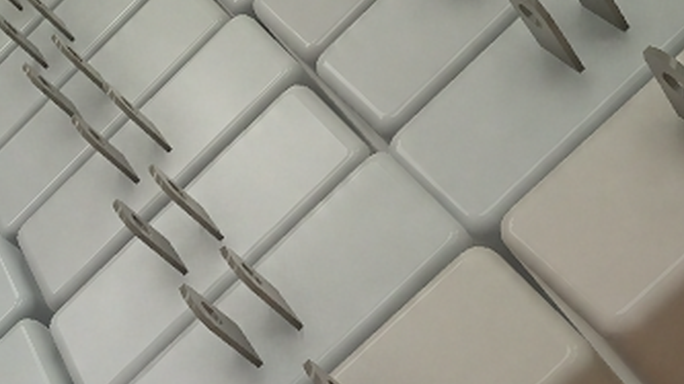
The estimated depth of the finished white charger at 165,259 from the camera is 161 mm.
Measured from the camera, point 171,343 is 158 mm away.
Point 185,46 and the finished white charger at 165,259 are 47 mm apart.
